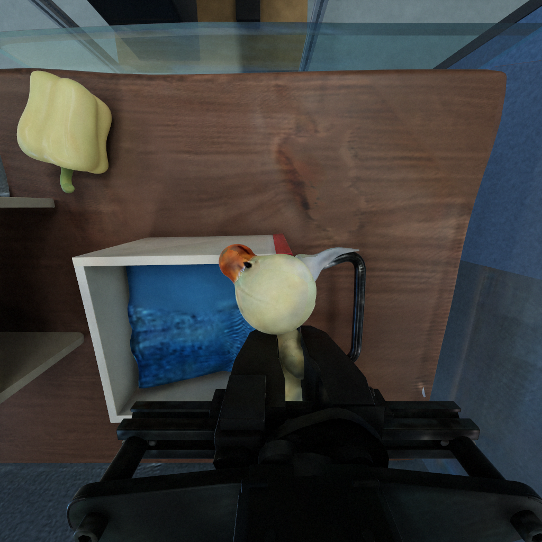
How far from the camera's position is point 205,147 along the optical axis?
0.196 meters

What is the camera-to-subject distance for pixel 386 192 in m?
0.206

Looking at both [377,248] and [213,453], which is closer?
[213,453]

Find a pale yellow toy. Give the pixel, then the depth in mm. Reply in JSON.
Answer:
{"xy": [276, 303], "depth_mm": 82}

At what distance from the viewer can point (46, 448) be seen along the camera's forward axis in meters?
0.277

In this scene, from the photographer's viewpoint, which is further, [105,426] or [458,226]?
[105,426]

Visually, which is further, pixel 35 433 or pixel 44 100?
pixel 35 433

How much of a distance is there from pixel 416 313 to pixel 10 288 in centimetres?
39.1

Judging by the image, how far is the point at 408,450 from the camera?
0.067 meters

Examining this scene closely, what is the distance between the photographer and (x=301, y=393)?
0.340ft

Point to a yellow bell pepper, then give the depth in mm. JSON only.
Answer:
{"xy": [57, 127], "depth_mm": 155}

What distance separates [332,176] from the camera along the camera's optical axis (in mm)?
202

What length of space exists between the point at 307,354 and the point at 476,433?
0.050m

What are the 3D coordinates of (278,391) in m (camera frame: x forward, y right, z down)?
(0.072, 0.002, 0.036)

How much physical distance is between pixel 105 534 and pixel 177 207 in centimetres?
19.8

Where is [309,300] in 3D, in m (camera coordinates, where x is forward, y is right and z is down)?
(0.088, 0.014, 0.011)

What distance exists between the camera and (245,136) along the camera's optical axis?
0.636 ft

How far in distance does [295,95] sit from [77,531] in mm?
241

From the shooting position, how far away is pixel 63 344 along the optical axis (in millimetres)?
216
